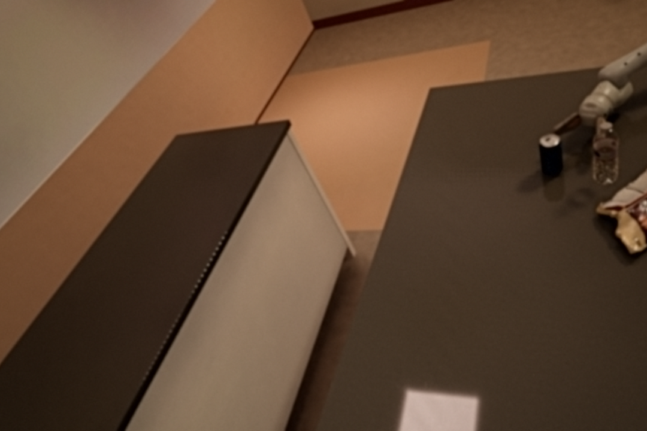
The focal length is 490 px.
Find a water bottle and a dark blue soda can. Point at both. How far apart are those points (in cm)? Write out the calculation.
Water bottle: at (607, 175), depth ~ 142.4 cm
Dark blue soda can: at (554, 157), depth ~ 149.4 cm
Offset in the image plane ~ 14.1 cm
Depth offset = 149.4 - 142.4 = 7.0 cm
Distance = sqrt(offset in the image plane**2 + depth offset**2) = sqrt(14.1**2 + 7.0**2) = 15.7 cm
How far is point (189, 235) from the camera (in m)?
1.808
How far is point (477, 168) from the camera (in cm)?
168.8
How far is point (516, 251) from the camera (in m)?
1.398
